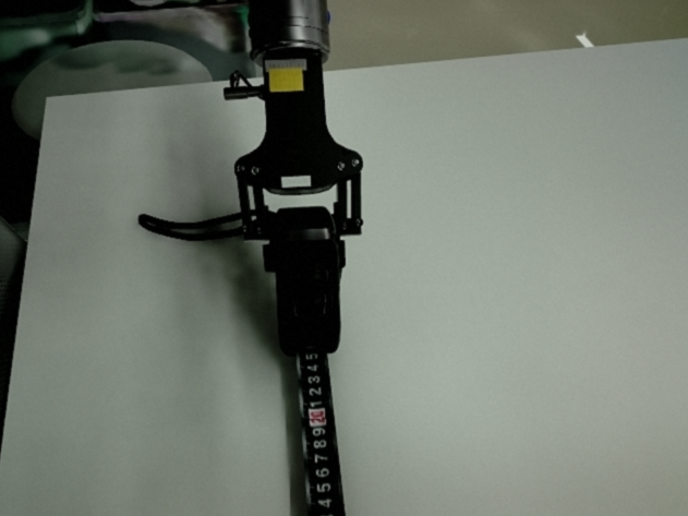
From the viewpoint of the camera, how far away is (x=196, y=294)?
0.593 meters

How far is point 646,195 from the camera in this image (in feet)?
2.283

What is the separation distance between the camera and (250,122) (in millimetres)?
768

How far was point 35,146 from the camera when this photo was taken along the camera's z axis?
936 millimetres

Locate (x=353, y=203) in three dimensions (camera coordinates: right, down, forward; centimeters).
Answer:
(0.7, -3.9, 52.8)

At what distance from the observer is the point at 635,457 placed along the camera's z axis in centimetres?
49.5

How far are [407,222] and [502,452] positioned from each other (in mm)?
237

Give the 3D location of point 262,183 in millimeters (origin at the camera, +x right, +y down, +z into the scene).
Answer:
(-59, -54, 539)

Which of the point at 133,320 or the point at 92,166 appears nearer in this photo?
the point at 133,320

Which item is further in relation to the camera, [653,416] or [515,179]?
[515,179]

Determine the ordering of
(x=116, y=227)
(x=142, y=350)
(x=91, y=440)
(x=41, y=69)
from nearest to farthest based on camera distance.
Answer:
(x=91, y=440) < (x=142, y=350) < (x=116, y=227) < (x=41, y=69)

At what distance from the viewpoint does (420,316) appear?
581mm

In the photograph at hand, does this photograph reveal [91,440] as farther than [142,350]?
No

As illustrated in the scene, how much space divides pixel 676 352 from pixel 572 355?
0.261 feet

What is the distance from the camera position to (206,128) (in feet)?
2.492

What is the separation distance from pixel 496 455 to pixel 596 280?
0.644 feet

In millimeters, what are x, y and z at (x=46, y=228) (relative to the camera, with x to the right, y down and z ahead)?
(-258, -26, 645)

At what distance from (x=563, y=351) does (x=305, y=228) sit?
21.9 cm

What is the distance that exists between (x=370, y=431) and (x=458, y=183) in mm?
287

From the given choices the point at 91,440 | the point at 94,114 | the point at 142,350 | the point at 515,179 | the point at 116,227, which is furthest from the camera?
the point at 94,114

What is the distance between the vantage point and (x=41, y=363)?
0.540m

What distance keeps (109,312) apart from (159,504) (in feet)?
0.566

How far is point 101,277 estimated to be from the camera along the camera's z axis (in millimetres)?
604
